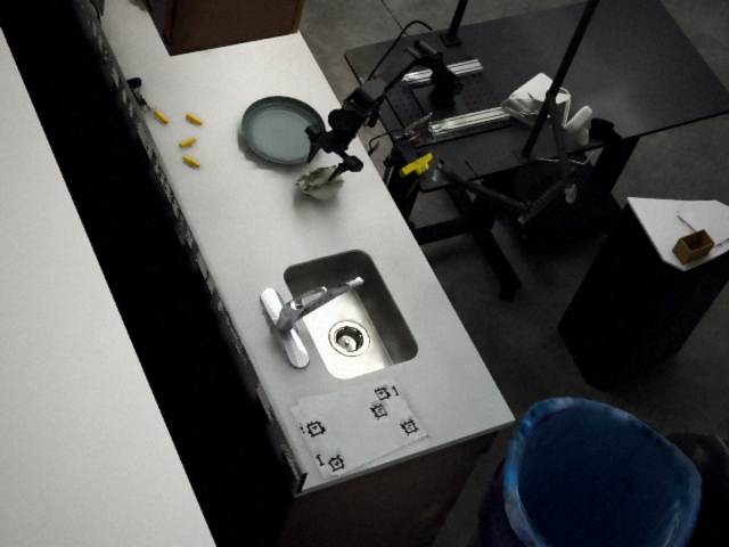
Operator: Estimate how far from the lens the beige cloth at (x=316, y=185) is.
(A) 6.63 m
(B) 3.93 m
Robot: (B) 3.93 m
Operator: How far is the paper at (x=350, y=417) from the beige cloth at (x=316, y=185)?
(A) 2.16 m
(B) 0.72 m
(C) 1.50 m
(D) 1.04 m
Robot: (B) 0.72 m
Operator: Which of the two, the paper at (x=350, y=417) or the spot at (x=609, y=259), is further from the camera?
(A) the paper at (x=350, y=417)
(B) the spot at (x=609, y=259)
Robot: (B) the spot at (x=609, y=259)
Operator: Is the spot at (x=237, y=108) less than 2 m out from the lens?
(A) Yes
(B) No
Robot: (B) No
